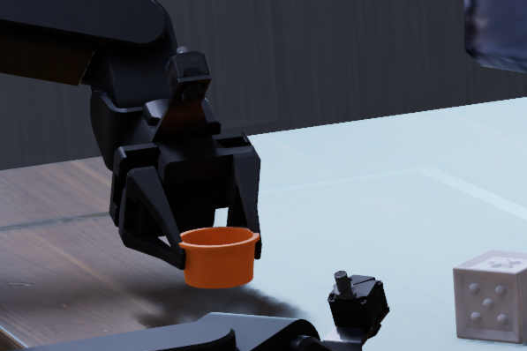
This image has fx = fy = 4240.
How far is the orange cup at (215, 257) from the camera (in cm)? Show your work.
Real size ≈ 4.9 cm
Opposite edges: (186, 257), (254, 257)
Apparent size = 254 − 186 = 68 px
Depth = focal length × real size / apparent size = 4240 × 4.9 / 68 = 305.5 cm
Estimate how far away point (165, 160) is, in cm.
307.4
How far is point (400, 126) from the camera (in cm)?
372.8
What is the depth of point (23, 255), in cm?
333.6
